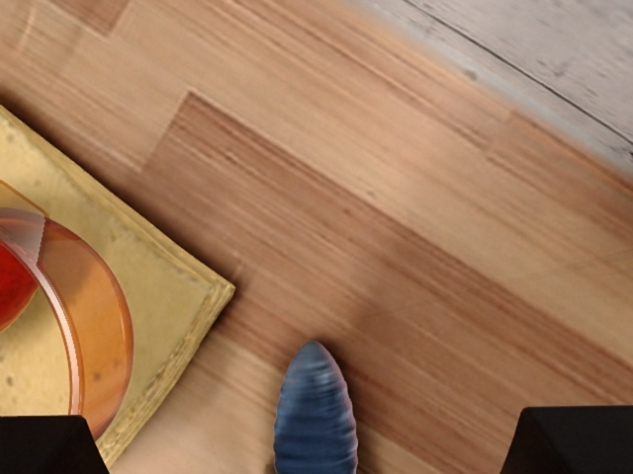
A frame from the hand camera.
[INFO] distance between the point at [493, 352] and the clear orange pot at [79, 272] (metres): 0.12
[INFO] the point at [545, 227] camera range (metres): 0.14
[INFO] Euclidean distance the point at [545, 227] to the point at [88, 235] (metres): 0.14
